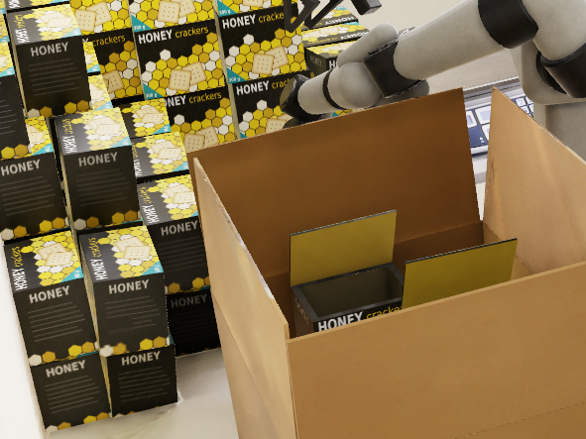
The depth at the spot at 69,81 is 213 cm.
As far as I can tell, the spot at 77,166 is 202 cm from the camera.
The range from the camera to the spot at 339,395 is 141 cm.
The spot at 156,118 lies at roughly 240 cm from the camera.
The z-distance from the camera to the spot at 478,357 is 144 cm.
